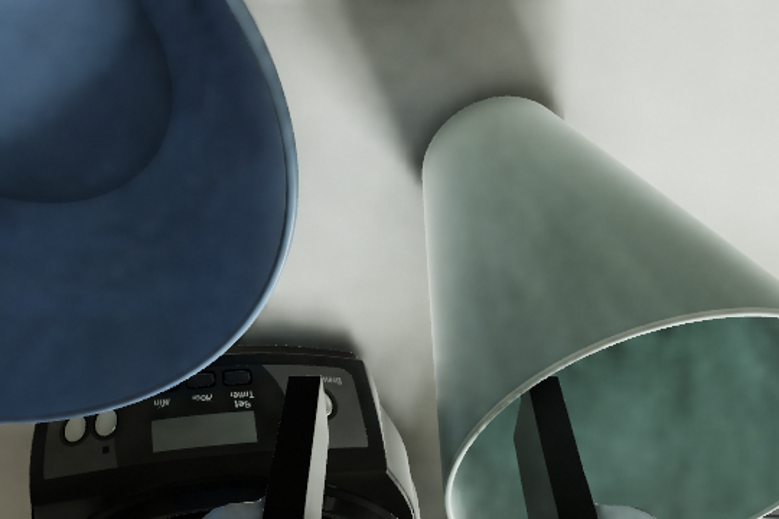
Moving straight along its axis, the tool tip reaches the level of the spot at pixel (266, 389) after 80 millimetres.
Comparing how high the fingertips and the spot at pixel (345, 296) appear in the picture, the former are lower.
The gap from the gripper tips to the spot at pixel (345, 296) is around 128 millimetres.
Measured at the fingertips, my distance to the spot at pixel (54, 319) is 142 millimetres.
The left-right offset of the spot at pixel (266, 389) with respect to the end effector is 58 millimetres left.
